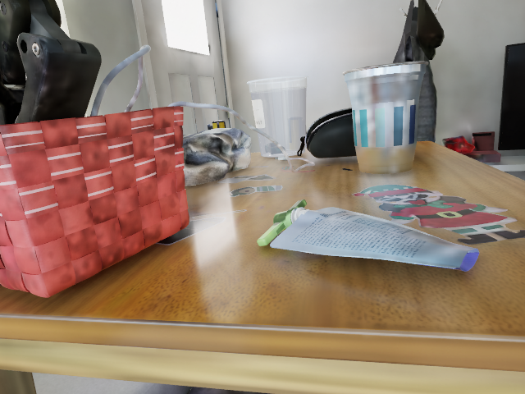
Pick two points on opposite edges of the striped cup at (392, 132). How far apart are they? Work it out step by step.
Actual span ≈ 12.4 cm
Edges: (384, 64), (398, 173)
Apparent span = sqrt((398 - 384)^2 + (173 - 64)^2) = 110 px
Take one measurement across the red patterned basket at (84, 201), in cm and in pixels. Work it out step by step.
Actual span ≈ 8.8 cm
Edges: (87, 116), (95, 274)
Apparent span = sqrt((95 - 87)^2 + (274 - 116)^2) = 158 px
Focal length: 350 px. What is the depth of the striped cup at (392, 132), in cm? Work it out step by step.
Distance = focal length * actual span / apparent span = 350 * 12.4 / 110 = 39.5 cm
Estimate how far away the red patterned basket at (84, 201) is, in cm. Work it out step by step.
Distance = focal length * actual span / apparent span = 350 * 8.8 / 158 = 19.5 cm
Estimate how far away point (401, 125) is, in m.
0.40
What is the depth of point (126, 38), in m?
1.85
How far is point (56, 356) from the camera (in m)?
0.25
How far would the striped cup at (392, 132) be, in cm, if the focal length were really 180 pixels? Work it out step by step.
Distance = focal length * actual span / apparent span = 180 * 12.4 / 110 = 20.3 cm
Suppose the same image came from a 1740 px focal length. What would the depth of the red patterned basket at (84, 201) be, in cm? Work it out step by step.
Distance = focal length * actual span / apparent span = 1740 * 8.8 / 158 = 96.9 cm
